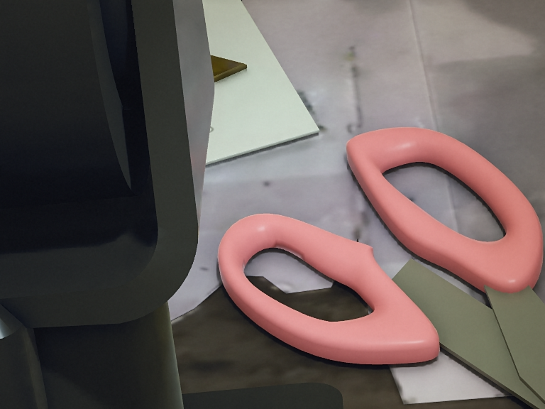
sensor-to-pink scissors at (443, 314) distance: 419 mm
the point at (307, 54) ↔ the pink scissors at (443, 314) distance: 139 mm
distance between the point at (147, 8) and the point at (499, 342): 246 mm
